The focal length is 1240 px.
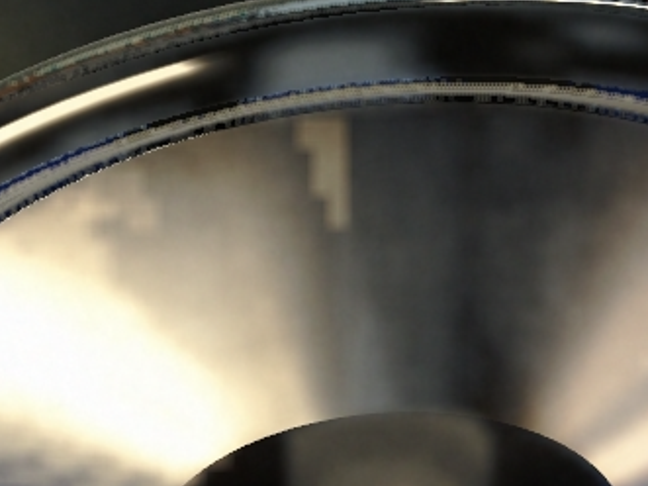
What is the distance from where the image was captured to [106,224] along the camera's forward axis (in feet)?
0.238

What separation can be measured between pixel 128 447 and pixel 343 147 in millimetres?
28

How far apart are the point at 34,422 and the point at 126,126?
0.093 feet

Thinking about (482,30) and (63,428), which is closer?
(482,30)

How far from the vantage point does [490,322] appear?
78mm

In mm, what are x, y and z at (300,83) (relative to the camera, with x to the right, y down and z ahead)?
(-1, -8, 63)

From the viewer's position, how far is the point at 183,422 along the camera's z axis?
0.270 feet

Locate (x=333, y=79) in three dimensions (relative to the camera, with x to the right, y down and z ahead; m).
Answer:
(0.000, -0.008, 0.062)

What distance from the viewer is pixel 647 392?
3.28 inches

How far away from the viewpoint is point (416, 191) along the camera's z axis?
0.072 m

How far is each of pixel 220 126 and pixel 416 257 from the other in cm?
1.5

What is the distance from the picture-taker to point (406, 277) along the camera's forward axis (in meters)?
0.075

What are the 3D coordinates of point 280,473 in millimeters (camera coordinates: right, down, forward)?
(-3, 16, 86)

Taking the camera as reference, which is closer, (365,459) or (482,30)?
(482,30)

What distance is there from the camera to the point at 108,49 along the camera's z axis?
6.1 centimetres

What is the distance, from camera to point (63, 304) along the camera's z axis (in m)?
0.076

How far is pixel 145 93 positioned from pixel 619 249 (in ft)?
0.100

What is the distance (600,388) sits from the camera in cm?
8.2

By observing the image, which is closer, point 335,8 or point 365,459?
point 335,8
